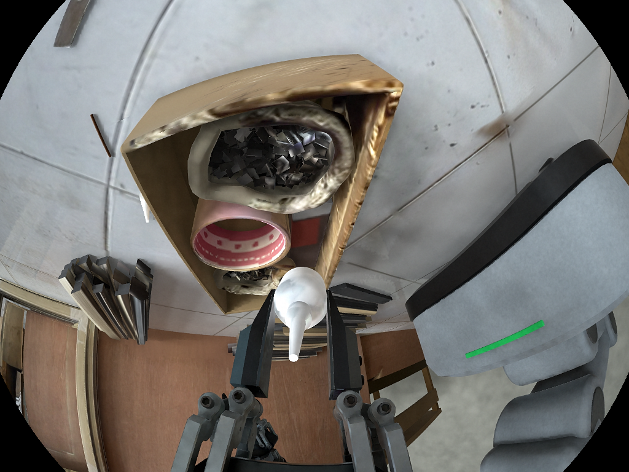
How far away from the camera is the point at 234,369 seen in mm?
84

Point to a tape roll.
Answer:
(204, 238)

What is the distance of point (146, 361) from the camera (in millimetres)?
456

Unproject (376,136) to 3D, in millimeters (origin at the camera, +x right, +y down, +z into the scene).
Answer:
(34, -53, 116)

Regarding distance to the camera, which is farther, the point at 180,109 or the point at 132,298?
the point at 132,298

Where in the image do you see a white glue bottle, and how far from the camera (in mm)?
[299, 289], 114 mm

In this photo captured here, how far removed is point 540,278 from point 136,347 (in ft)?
2.772

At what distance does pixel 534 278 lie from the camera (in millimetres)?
209

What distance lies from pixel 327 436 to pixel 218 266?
32.91 inches

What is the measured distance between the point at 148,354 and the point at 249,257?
54.0cm

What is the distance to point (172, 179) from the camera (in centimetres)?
15.1

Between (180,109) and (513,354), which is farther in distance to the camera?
(513,354)

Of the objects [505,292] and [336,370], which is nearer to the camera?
[336,370]

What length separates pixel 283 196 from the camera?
17.0cm

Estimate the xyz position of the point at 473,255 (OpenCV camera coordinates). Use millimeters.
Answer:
(251, 31, 314)

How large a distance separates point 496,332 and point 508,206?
188 mm

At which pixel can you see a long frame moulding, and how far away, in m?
(140,330), 0.343 m

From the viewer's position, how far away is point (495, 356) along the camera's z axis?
259 millimetres

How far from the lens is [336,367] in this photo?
86 millimetres

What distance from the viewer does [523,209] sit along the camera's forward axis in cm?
22.5
